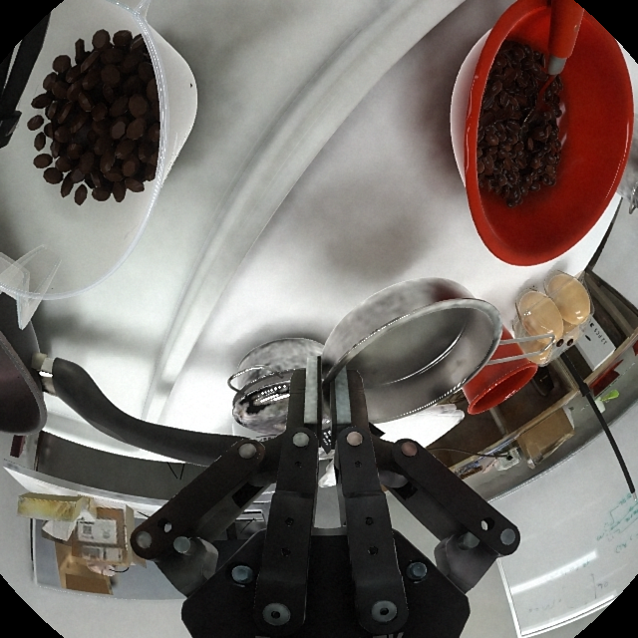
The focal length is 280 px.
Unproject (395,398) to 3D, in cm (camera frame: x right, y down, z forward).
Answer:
(4.8, 5.0, 16.7)

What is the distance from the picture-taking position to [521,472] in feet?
3.158

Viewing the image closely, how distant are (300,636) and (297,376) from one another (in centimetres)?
10.0

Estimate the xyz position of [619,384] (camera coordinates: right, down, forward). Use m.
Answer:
(1.399, 0.304, 0.741)

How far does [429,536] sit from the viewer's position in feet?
3.683

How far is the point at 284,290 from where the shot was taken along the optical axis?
19.0 cm

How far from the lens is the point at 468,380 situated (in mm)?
149

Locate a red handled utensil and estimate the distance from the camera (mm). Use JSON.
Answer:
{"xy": [537, 108], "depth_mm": 94}

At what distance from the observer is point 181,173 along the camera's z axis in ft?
0.375

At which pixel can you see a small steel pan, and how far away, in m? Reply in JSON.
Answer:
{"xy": [387, 334], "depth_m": 0.137}

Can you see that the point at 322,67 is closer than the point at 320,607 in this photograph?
No

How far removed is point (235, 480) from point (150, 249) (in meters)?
0.131

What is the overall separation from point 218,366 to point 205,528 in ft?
0.569

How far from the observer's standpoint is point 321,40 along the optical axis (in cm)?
8.1

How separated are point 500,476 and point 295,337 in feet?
4.698

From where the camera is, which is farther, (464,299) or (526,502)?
(526,502)

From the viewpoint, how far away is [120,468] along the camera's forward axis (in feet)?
4.135

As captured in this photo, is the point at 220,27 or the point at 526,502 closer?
the point at 220,27

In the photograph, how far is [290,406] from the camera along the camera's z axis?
10.8 cm
